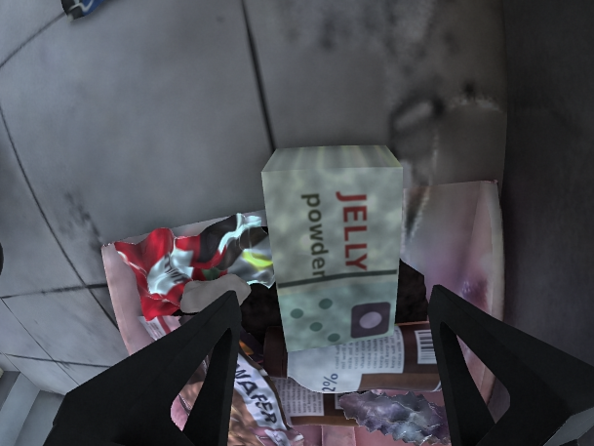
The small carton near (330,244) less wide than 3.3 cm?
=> no
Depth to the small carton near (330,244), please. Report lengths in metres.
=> The camera is 0.144 m from the small carton near (330,244).
